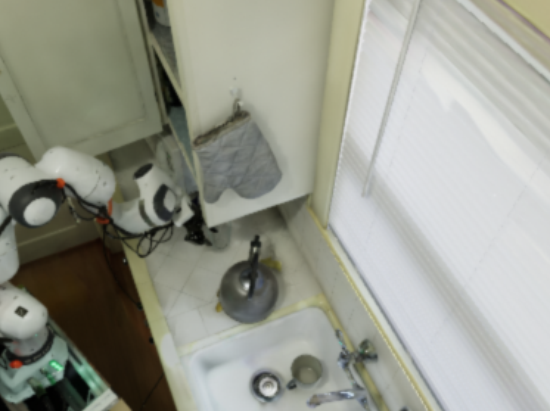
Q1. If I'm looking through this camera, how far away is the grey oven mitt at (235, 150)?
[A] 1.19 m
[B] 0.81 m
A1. A

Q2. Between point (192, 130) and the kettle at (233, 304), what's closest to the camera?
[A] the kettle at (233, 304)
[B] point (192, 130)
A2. B

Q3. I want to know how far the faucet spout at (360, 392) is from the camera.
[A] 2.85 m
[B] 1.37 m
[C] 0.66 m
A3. B

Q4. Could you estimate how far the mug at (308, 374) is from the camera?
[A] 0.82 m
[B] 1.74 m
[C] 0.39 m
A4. B

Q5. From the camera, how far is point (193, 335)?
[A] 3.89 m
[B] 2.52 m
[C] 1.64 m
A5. C

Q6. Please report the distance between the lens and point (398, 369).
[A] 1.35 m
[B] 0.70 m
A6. A

